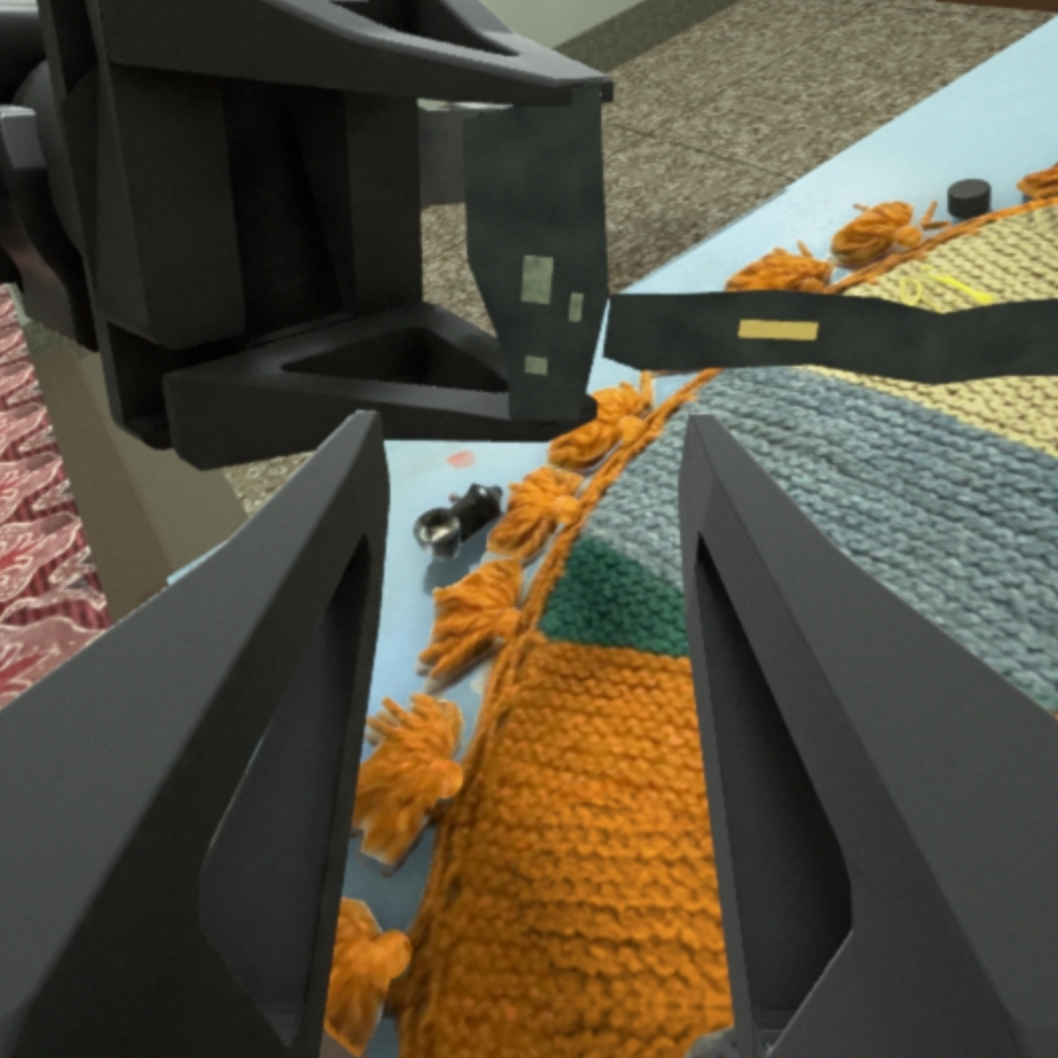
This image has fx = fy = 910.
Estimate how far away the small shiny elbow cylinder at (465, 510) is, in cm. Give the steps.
Physical span ~ 3.4 cm
Opposite edges: (422, 550), (494, 484)
Span in the image = sqrt((494 - 422)**2 + (550 - 484)**2) = 98 px
Distance = focal length * physical span / span in the image = 910 * 3.4 / 98 = 31.6 cm
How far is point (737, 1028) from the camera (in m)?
0.09
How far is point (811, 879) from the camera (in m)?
0.09
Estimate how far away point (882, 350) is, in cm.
14.2
